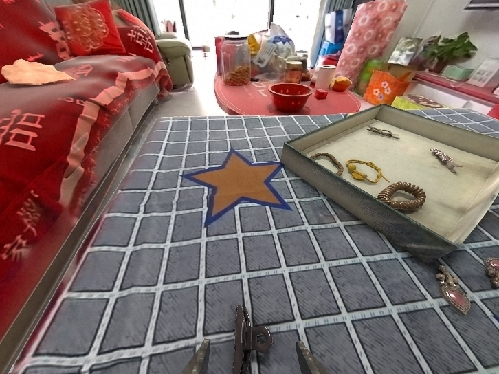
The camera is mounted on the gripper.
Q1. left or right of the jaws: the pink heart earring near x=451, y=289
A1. right

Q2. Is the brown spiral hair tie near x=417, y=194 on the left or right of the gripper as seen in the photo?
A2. right

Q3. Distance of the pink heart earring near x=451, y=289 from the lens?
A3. 15.4 cm

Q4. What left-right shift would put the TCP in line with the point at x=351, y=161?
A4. 16.6 cm right

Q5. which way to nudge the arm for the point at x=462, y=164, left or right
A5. right

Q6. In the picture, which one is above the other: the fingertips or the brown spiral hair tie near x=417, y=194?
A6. the brown spiral hair tie near x=417, y=194

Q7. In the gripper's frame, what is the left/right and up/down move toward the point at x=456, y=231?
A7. 21.2 cm right, then 5.7 cm up

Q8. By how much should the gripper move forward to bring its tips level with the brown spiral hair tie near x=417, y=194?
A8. 10.6 cm

